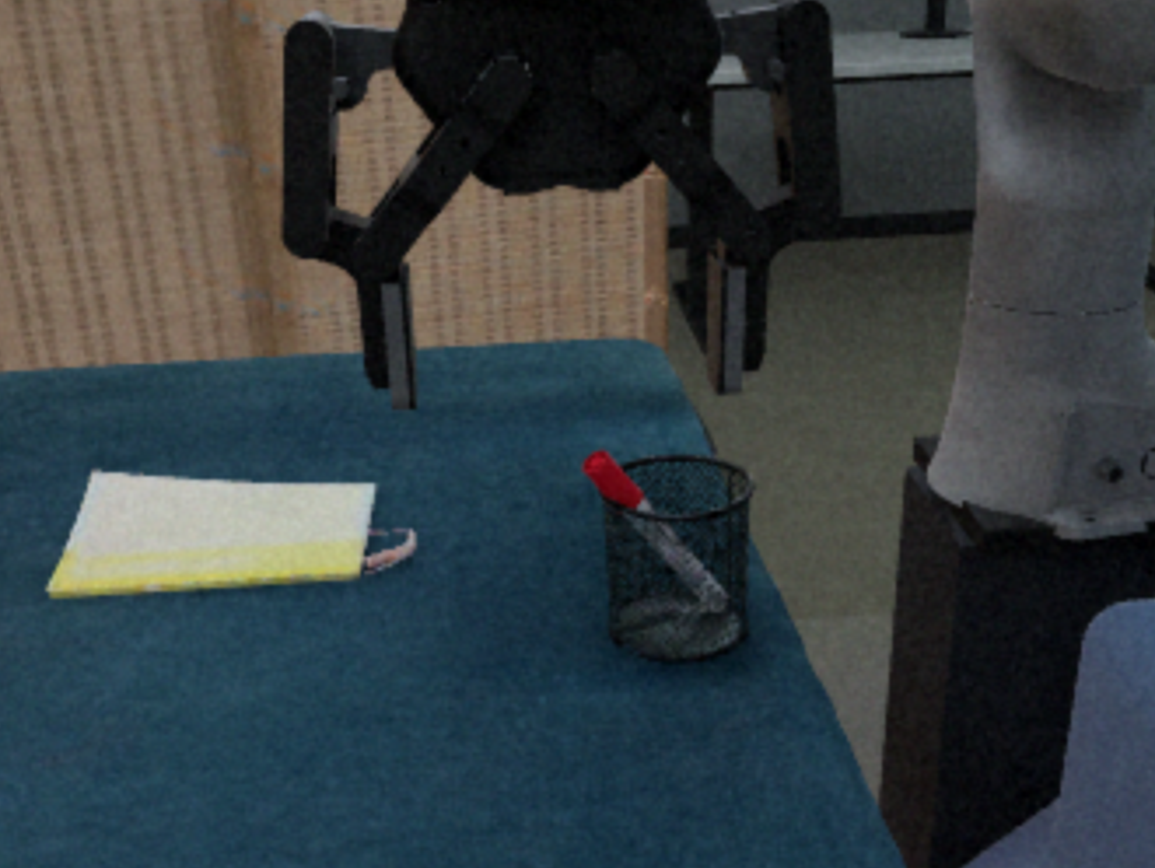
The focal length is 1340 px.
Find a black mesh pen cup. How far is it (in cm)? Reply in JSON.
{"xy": [719, 635], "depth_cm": 80.1}
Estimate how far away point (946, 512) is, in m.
0.952
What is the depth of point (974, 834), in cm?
100.8
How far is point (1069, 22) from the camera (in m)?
0.735
